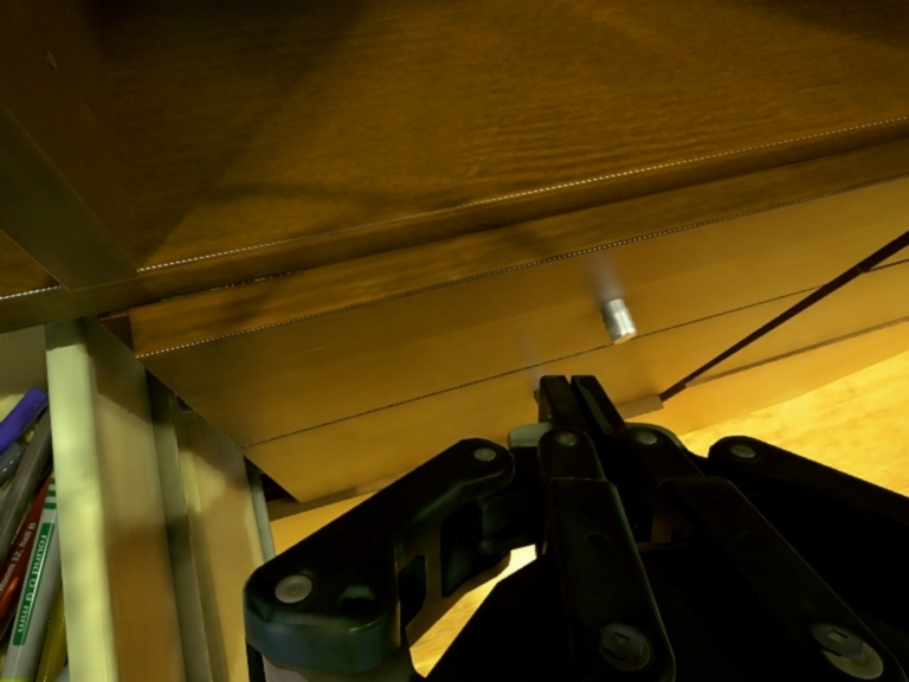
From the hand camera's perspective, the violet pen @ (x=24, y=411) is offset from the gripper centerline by 34mm down.
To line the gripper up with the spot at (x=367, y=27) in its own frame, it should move 63mm left and 110mm up.
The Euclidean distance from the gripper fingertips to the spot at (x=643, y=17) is 153mm.
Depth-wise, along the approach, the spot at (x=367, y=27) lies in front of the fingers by 68mm.
